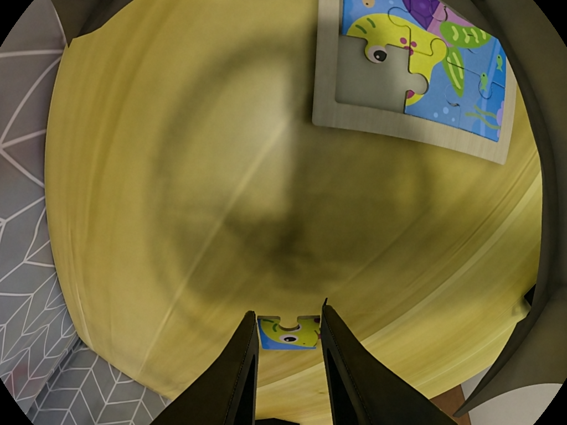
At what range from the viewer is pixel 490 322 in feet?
0.443

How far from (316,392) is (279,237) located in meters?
0.233

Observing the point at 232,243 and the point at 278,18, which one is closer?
the point at 278,18

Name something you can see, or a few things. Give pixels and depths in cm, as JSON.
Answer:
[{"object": "sea turtle puzzle board", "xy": [346, 92], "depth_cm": 8.2}]

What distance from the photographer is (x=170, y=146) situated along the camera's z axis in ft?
0.343

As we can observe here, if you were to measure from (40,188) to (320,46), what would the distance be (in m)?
0.267

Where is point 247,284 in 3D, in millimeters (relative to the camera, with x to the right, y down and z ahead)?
(-23, 46, 138)

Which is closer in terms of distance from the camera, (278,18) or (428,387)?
(278,18)

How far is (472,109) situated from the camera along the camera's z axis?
0.071 m

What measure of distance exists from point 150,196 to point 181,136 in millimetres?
45

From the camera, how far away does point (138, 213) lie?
0.127 meters

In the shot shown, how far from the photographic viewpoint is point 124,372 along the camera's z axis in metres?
0.363

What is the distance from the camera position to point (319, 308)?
0.140 metres

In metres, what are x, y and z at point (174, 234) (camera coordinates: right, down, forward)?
(-0.068, 0.014, 0.129)

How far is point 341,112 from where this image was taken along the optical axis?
0.084 meters

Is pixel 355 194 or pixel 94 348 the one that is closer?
pixel 355 194

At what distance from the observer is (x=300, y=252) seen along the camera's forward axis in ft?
0.399

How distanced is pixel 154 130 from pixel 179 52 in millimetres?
43
